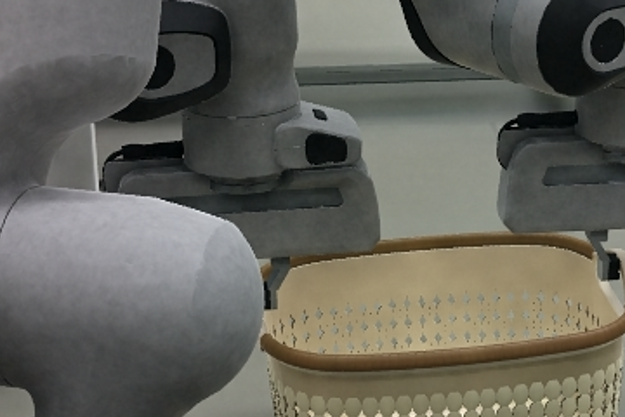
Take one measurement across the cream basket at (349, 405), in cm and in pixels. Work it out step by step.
True size ≈ 26.7 cm
Edges: (270, 389), (623, 360)
Apparent size = √((623 - 270)² + (389 - 360)²) = 354 px
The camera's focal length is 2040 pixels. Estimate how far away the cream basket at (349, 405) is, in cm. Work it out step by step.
Distance = focal length · true size / apparent size = 2040 · 26.7 / 354 = 153.9 cm
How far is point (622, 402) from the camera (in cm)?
177.0
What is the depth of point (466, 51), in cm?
147.2
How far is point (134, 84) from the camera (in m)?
1.083
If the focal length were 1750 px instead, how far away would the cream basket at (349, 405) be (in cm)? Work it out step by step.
Distance = focal length · true size / apparent size = 1750 · 26.7 / 354 = 132.0 cm
